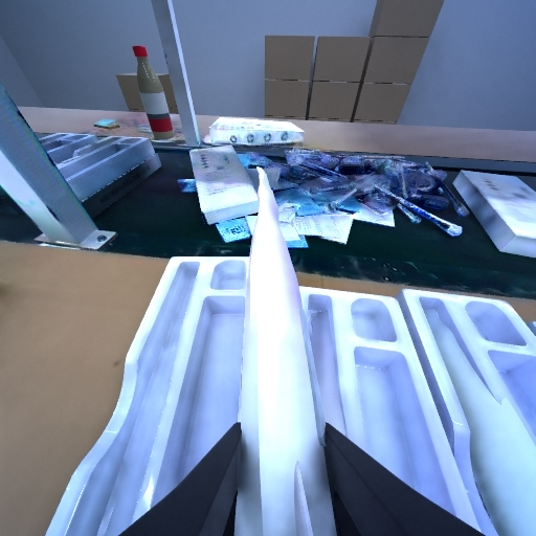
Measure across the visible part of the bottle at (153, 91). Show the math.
True size ≈ 6.7 cm
Endpoints: (140, 95), (163, 89)
Apparent size = √((163 - 140)² + (95 - 89)²) = 24 px
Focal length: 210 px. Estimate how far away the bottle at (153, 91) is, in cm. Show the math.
Distance from the camera = focal length × true size / apparent size = 210 × 6.7 / 24 = 58.6 cm
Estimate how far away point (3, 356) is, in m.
0.194
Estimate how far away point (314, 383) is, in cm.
6.4
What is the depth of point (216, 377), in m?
0.182
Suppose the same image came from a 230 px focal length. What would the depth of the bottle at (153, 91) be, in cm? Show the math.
Distance from the camera = focal length × true size / apparent size = 230 × 6.7 / 24 = 64.2 cm
